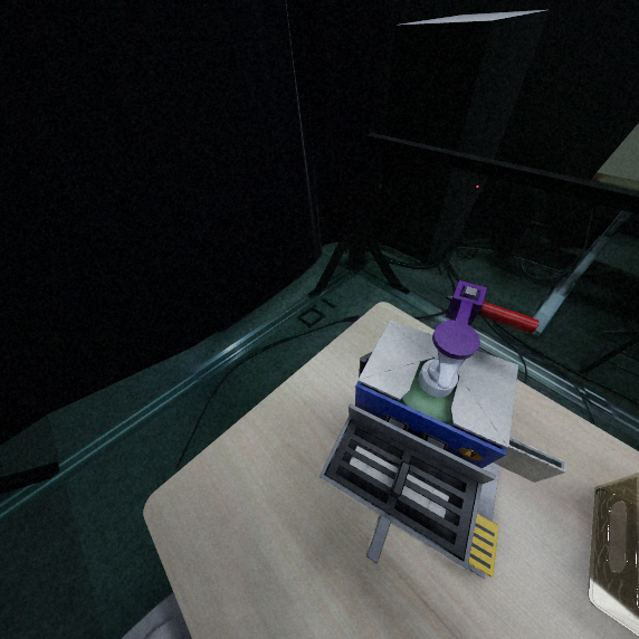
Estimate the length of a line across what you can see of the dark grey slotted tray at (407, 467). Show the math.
Actual size ≈ 6.3 cm
Opposite edges: (393, 517), (424, 455)
Apparent size = √((424 - 393)² + (517 - 455)²) = 69 px
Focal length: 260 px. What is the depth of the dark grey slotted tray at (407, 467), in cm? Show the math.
Depth = focal length × actual size / apparent size = 260 × 6.3 / 69 = 23.7 cm
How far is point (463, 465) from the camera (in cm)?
23.6
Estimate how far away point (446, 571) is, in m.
0.34
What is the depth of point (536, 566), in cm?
33.4
